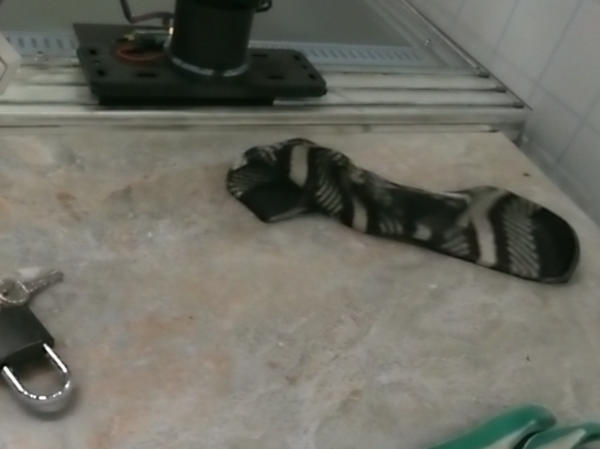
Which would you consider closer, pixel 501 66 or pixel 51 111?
pixel 51 111

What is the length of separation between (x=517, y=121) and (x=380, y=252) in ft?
1.01

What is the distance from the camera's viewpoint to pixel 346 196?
476 millimetres

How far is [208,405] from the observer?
0.33 metres

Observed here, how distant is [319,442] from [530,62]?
0.49 m

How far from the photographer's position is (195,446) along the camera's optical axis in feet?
1.03

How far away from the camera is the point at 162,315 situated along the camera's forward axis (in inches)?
14.70

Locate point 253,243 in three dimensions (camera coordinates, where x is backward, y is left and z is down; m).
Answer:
(-0.441, 0.030, 0.013)

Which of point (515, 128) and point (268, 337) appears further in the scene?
point (515, 128)

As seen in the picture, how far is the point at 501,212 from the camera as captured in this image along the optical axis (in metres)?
0.52

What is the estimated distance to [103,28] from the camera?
61.6cm

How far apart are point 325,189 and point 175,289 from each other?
0.14 m

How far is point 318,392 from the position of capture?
1.174 feet

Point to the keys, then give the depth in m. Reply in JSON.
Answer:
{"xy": [15, 289], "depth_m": 0.354}

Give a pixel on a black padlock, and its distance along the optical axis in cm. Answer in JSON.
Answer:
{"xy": [21, 346], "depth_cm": 31.6}

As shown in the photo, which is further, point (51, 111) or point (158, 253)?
point (51, 111)

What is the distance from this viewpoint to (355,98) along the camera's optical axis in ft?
2.11

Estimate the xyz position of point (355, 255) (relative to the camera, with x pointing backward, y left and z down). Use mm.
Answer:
(-457, -35, 21)

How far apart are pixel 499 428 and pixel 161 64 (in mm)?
380

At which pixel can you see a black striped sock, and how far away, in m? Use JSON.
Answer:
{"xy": [274, 177], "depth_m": 0.477}
